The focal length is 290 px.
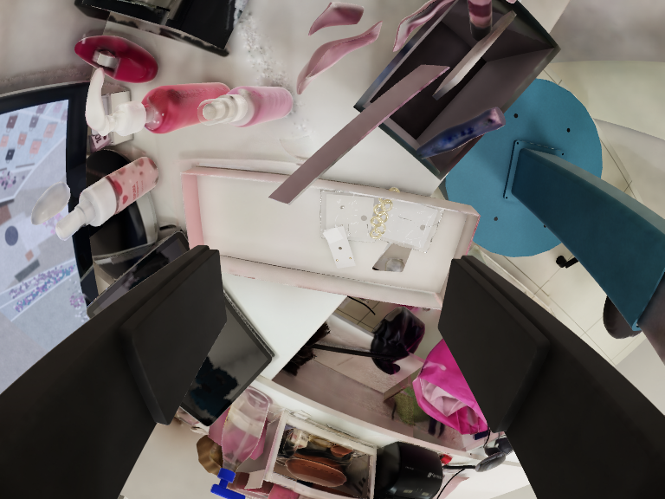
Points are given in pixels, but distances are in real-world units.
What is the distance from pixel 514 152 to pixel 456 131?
0.740m

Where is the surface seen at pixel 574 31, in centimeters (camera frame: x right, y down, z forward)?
(61.4, -55.3, 40.9)

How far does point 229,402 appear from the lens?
0.400 meters

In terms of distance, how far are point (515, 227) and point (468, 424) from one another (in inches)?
23.14

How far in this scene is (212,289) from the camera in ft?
0.228

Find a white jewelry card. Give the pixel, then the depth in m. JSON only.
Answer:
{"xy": [355, 210], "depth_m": 0.308}

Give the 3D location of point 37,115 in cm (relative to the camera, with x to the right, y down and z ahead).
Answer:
(-30.0, -13.6, 16.6)

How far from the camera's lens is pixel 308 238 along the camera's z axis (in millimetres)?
337

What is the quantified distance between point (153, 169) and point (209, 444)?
1.631 feet

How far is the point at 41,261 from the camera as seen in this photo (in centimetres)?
24.1

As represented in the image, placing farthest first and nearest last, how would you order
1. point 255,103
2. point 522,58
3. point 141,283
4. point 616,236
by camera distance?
point 616,236
point 255,103
point 522,58
point 141,283

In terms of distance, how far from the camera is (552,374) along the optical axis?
0.034 meters

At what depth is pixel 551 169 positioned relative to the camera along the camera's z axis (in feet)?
1.651

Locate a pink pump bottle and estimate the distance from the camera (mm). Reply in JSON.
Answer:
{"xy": [273, 104], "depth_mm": 215}

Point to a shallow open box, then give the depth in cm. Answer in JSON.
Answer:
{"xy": [209, 193], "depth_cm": 32.7}

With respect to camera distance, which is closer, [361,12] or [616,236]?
[361,12]

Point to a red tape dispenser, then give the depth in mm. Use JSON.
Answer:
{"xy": [100, 48], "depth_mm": 214}

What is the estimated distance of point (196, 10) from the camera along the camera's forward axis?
16.6cm

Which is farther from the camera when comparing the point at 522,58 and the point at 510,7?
the point at 522,58

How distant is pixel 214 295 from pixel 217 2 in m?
0.262

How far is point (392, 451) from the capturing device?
529 millimetres

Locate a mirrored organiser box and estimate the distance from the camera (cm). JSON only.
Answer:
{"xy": [443, 59], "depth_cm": 18.8}
